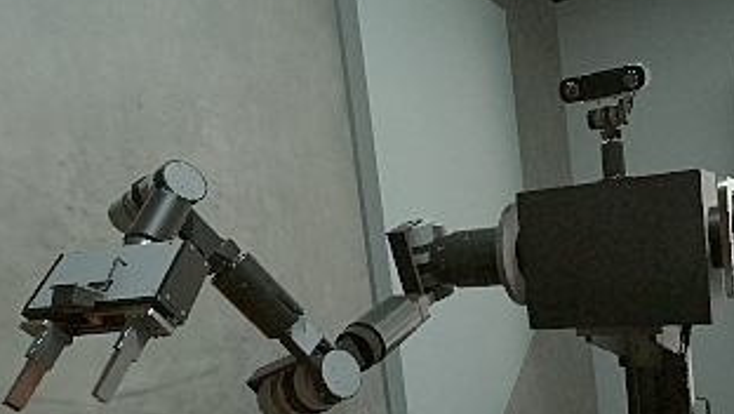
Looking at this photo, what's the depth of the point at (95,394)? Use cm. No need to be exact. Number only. 61
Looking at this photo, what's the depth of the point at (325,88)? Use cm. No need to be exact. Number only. 183
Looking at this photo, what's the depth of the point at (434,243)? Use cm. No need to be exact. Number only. 119
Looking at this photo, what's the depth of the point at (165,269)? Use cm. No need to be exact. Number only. 69
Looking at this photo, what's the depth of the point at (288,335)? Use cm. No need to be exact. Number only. 89
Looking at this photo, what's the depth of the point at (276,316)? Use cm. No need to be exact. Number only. 87
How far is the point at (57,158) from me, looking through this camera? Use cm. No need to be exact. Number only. 130
